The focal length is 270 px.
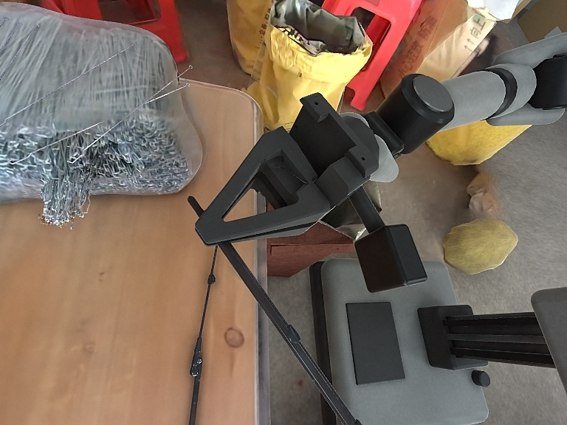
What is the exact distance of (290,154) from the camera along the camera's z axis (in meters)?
0.174

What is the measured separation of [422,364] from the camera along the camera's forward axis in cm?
75.1

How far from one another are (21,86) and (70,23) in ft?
0.357

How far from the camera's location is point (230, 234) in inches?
6.25

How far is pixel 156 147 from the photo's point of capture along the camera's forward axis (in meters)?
0.246

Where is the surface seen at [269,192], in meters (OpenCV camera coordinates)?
(-0.010, -0.014, 0.194)

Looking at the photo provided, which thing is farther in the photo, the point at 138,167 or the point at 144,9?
the point at 144,9

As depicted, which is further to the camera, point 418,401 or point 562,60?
point 418,401

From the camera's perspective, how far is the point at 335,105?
91.2 centimetres

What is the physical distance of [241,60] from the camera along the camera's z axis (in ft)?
4.012

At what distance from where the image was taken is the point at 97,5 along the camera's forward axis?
82.1cm

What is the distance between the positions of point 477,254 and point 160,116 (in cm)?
122.6

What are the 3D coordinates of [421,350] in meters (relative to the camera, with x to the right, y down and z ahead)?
(0.397, 0.397, 0.767)

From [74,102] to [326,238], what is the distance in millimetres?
486

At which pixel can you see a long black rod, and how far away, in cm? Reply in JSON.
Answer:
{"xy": [339, 403], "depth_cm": 14.6}

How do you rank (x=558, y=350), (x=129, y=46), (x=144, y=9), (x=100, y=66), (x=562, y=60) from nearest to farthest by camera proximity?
(x=100, y=66) → (x=129, y=46) → (x=562, y=60) → (x=558, y=350) → (x=144, y=9)

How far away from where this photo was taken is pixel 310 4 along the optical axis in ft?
2.874

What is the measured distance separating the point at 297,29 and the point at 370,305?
100.5 centimetres
